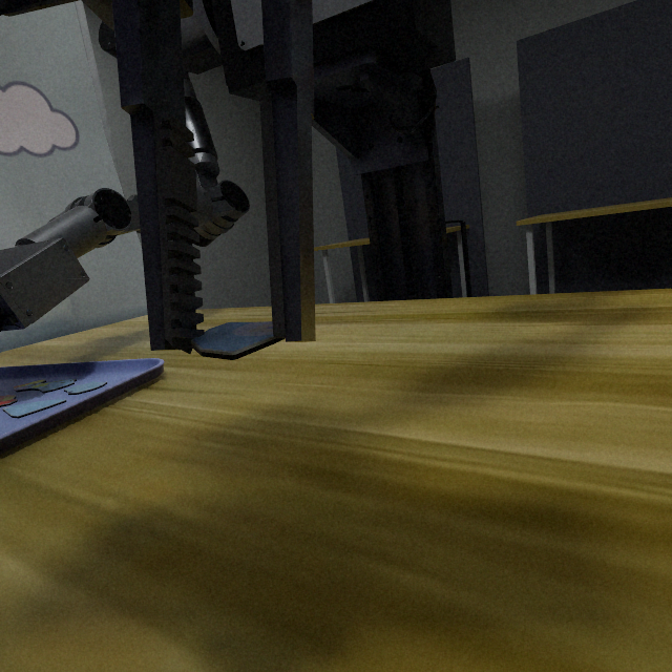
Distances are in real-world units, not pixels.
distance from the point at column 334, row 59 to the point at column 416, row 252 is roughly 396 millimetres
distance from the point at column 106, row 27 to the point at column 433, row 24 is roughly 551 millimetres
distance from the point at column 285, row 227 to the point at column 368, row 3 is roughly 618 millimetres
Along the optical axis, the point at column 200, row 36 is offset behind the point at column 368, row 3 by 185 millimetres.
